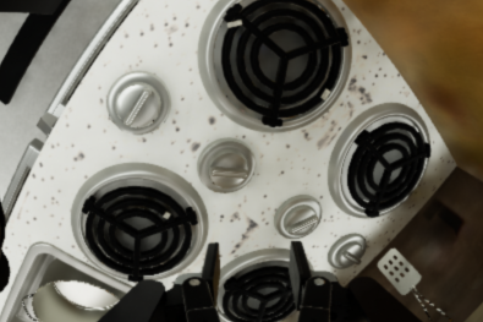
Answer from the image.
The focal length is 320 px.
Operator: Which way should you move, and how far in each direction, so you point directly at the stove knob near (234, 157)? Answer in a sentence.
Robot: To line the gripper up with the stove knob near (234, 157), it should move 0.015 m to the left and 0.031 m up.
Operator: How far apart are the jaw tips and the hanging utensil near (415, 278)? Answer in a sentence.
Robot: The distance separating the hanging utensil near (415, 278) from the fingertips is 0.192 m.
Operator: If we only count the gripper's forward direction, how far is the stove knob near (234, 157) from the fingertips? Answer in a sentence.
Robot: Ignoring sideways offset, the stove knob near (234, 157) is ahead of the fingertips along the gripper's pointing direction by 0.100 m.
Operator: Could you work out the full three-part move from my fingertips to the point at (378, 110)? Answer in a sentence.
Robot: The displacement from the fingertips to the point at (378, 110) in the end-effector frame is 0.121 m to the right, 0.069 m up and 0.131 m forward.
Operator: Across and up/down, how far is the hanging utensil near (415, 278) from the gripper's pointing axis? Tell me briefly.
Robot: You'd move 0.160 m to the right and 0.081 m down.
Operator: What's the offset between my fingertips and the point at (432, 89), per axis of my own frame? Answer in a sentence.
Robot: Along the gripper's own axes, the point at (432, 89) is offset from the fingertips by 0.164 m to the right, 0.095 m up and 0.104 m forward.
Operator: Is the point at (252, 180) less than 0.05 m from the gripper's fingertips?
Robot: no
